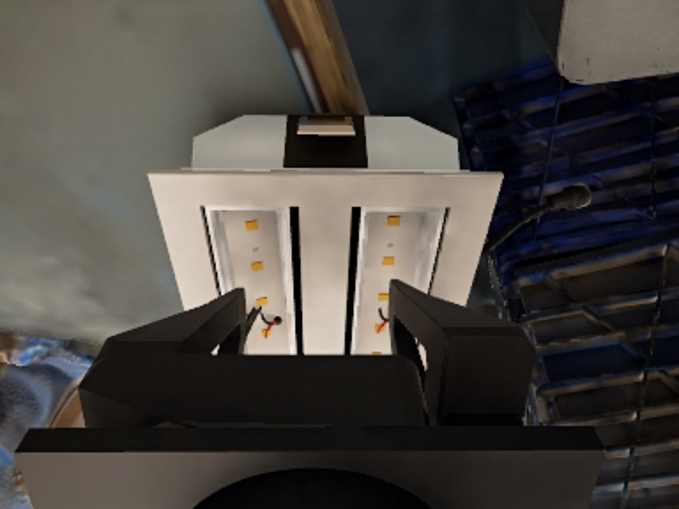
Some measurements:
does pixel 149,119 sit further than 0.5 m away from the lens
No
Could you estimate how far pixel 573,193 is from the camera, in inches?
Approx. 10.9 in
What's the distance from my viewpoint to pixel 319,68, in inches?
Approx. 7.3 in
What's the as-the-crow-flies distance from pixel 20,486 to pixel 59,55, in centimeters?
Approx. 21.7 cm
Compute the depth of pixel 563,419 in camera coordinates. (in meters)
Approx. 0.615 m
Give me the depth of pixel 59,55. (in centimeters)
Approx. 18.0 cm
